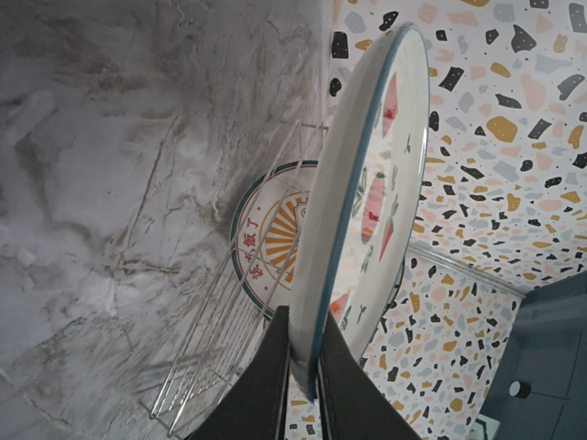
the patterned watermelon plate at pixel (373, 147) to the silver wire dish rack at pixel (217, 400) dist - 22 cm
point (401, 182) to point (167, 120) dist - 17 cm
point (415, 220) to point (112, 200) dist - 84 cm
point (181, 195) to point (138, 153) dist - 6 cm
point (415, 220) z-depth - 82 cm
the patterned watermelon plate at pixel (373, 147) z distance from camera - 12 cm
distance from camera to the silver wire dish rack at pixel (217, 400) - 20 cm
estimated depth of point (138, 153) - 14 cm
